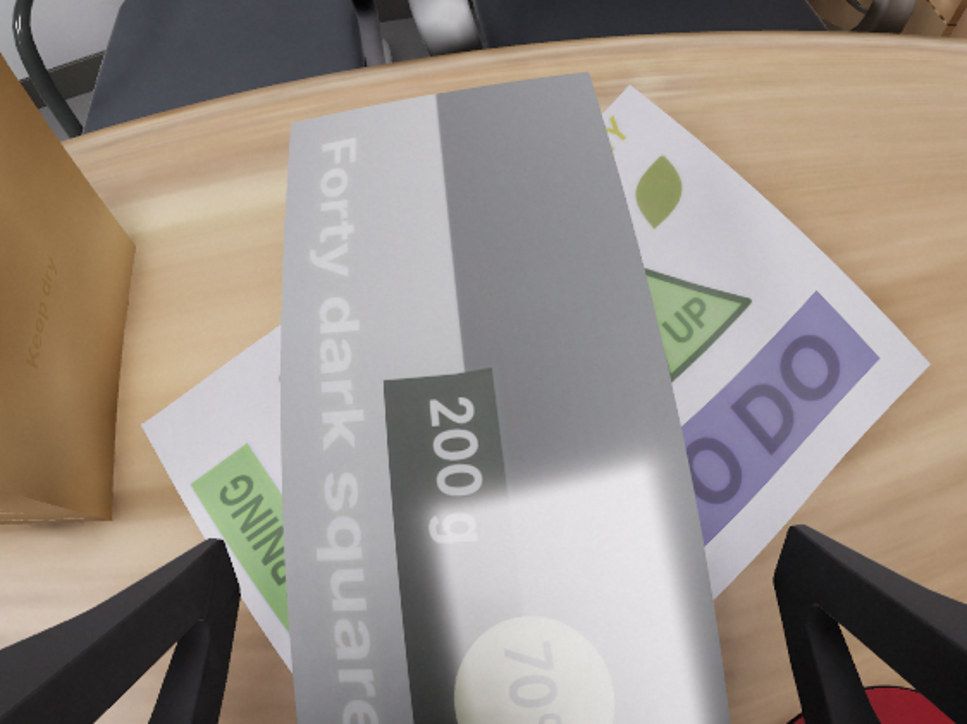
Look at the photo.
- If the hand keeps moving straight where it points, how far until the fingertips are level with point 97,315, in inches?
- approximately 3.2 inches
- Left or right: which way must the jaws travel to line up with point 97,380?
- left
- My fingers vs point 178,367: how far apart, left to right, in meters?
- left 0.098 meters
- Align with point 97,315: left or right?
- left
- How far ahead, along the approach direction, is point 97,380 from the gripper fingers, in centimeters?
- approximately 6.9 centimeters
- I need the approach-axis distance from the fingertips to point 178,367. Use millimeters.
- approximately 86 millimeters
